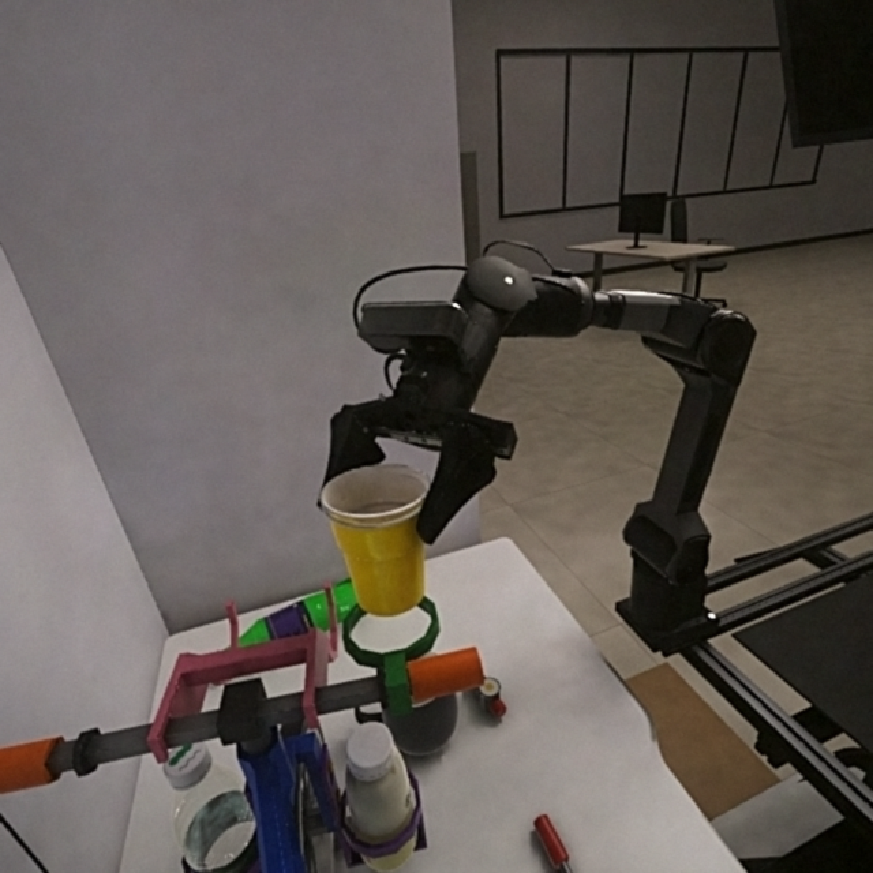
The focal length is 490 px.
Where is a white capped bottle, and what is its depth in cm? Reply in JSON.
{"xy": [388, 775], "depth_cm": 40.5}
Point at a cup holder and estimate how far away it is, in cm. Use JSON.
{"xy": [403, 707], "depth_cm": 31.9}
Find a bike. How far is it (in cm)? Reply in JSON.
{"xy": [296, 846], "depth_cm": 34.4}
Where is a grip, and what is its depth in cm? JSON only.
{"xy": [30, 771], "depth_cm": 29.0}
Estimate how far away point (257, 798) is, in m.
0.319
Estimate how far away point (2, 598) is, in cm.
42.2
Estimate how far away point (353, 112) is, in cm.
62.1
